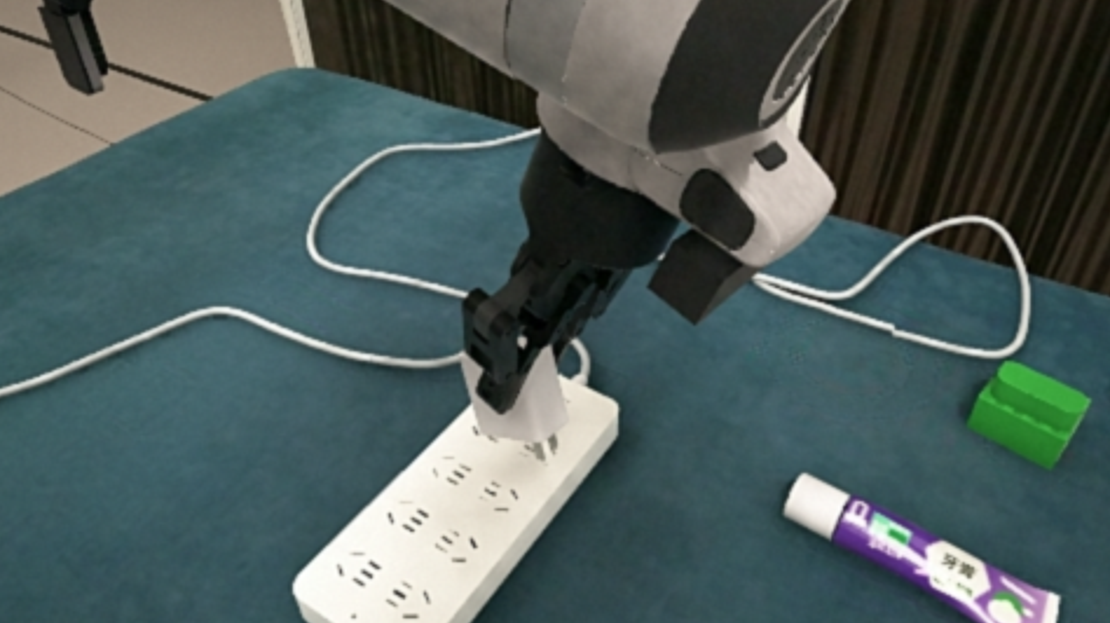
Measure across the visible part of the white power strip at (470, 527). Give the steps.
True span ≈ 9.6 cm
Opposite edges: (409, 466), (512, 568)
Apparent span = √((512 − 409)² + (568 − 466)²) = 145 px
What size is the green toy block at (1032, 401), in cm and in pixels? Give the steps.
True span ≈ 6.0 cm
Opposite edges: (1009, 449), (1046, 374)
Apparent span = √((1046 − 1009)² + (449 − 374)²) = 84 px
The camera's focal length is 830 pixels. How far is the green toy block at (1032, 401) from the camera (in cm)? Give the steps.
Depth = focal length × true span / apparent span = 830 × 6.0 / 84 = 59.3 cm
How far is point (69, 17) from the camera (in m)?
0.36
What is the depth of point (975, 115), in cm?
109.9
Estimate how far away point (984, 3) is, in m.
1.03
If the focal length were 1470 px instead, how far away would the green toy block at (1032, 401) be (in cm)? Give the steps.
Depth = focal length × true span / apparent span = 1470 × 6.0 / 84 = 105.0 cm
